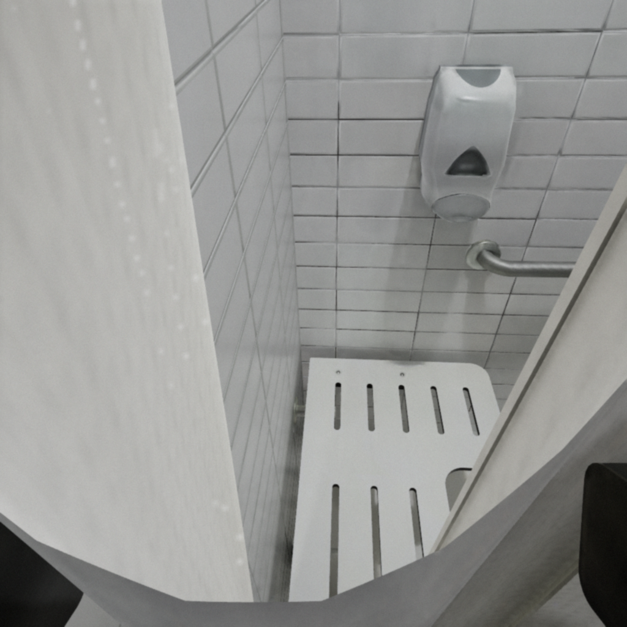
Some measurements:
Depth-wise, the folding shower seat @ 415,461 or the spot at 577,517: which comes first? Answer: The spot at 577,517 sits closer.
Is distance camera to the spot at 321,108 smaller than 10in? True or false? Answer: false
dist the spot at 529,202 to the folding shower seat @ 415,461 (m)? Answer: Roughly 0.660m in a straight line.
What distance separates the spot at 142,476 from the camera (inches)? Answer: The spot at 142,476 sits about 2.5in away.
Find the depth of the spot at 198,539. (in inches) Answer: 4.1in, roughly.
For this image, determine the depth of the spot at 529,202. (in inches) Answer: It's roughly 39.4in from the lens.
